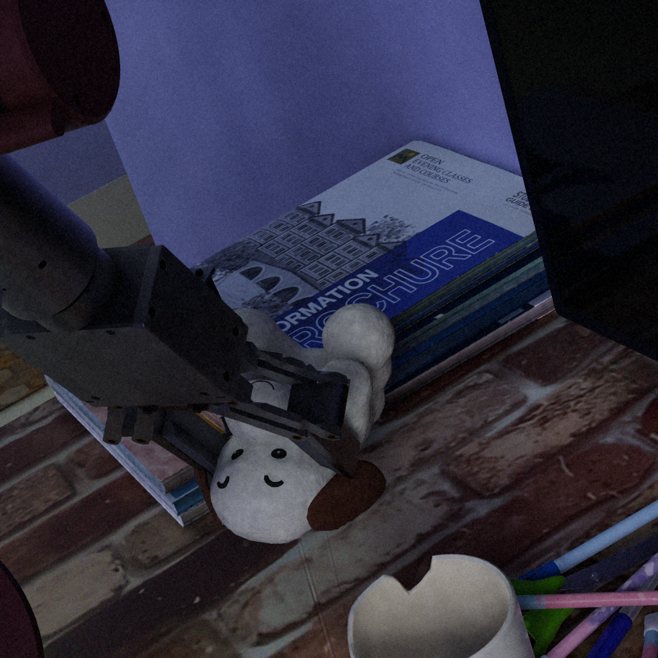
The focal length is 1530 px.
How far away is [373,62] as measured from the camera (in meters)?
1.185

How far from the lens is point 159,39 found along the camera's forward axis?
5.024 ft

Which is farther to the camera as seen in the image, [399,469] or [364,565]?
[399,469]

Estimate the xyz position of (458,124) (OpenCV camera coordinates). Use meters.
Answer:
(0.095, -0.150, 1.124)

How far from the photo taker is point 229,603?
85.5 cm

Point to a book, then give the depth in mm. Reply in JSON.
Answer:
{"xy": [524, 296], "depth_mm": 1008}

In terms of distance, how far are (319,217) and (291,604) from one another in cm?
36.4

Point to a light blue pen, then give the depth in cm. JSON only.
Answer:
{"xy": [608, 540], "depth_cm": 79.3}

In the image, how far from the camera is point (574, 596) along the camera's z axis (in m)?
0.739

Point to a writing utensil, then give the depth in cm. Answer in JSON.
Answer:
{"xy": [615, 601], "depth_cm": 73.3}

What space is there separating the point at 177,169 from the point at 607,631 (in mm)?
1045

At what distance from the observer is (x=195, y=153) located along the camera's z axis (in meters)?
1.609

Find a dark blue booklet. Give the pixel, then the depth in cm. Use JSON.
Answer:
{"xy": [509, 271], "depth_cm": 99.8}

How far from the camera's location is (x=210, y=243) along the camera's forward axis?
5.628 feet

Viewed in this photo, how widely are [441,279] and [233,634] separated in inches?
11.05

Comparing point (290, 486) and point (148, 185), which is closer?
point (290, 486)

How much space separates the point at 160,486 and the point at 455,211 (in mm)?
291

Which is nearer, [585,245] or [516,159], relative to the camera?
[585,245]

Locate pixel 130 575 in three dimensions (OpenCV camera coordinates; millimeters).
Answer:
(-118, 146, 905)

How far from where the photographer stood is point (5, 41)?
1.602ft

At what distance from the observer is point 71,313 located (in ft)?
2.127
